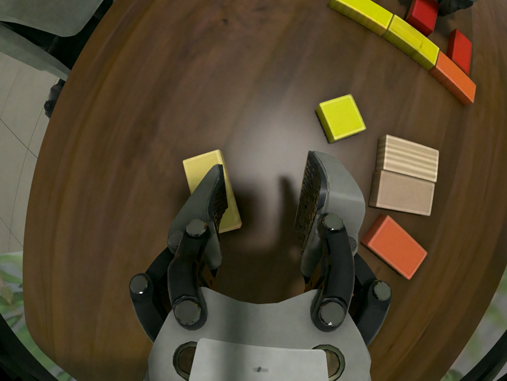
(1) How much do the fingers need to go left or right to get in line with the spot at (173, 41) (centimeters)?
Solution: Around 8.6 centimeters to the left.
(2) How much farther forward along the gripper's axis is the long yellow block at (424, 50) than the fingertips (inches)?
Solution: Still 4.7 inches.
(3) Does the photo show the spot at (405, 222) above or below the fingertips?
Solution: In the photo, the spot at (405, 222) is below the fingertips.
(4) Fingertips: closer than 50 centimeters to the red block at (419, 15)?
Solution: yes
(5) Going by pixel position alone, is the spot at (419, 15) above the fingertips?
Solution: Yes.
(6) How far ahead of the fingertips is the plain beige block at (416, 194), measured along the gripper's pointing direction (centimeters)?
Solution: 1.4 centimeters from the fingertips.
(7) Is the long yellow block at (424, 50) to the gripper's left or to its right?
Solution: Right, no doubt.
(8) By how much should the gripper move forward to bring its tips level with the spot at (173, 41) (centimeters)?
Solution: That'd be 12.6 centimeters.
